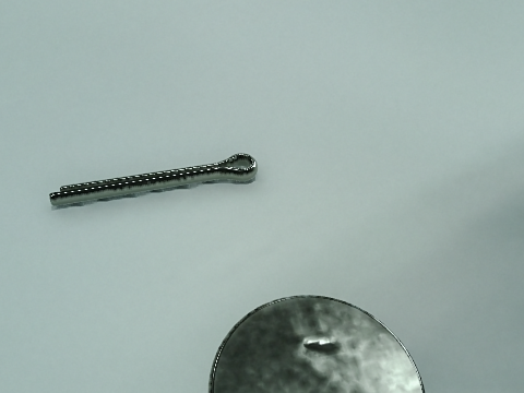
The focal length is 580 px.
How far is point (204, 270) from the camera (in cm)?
13.4
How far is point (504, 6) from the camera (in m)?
0.222
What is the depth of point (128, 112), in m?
0.166
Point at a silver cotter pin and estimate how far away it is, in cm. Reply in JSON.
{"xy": [108, 185], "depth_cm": 14.3}
